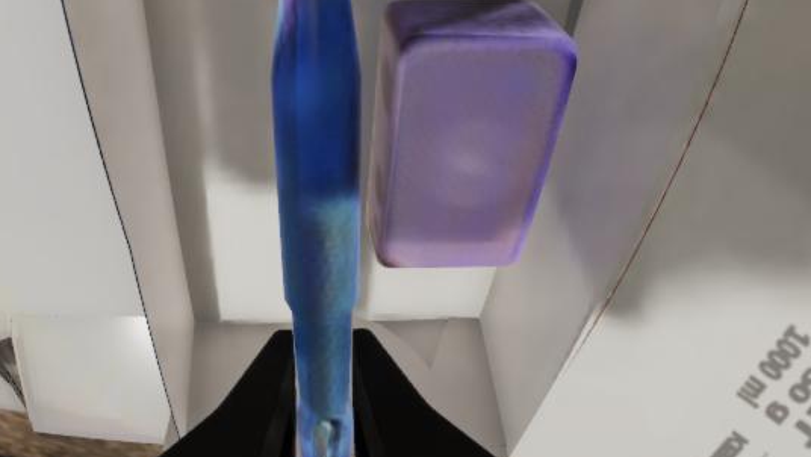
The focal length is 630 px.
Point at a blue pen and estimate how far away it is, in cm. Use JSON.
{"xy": [301, 44], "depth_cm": 6.8}
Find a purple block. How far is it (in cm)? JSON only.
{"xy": [489, 96], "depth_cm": 13.4}
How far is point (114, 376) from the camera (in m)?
0.217
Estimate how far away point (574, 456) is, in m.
0.155
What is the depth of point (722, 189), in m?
0.101
